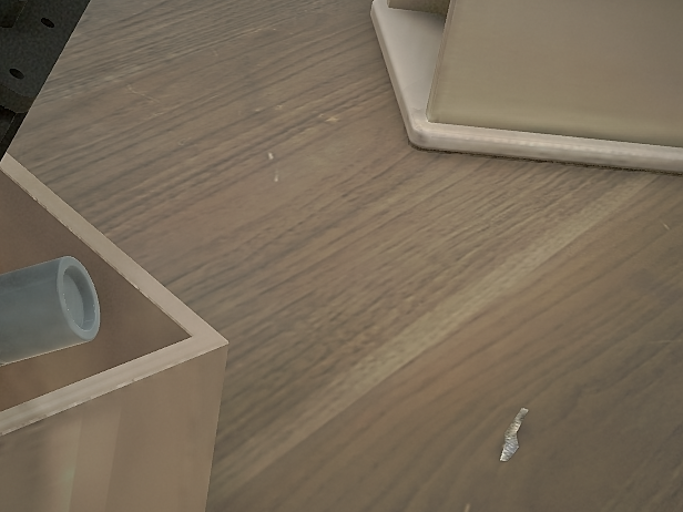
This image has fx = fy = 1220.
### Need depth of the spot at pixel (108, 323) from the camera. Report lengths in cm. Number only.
26.3

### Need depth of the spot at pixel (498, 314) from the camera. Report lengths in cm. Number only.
42.4

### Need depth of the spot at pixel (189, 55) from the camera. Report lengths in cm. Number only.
56.0

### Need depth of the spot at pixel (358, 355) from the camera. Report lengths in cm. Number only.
39.1

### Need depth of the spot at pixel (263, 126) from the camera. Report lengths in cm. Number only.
51.3

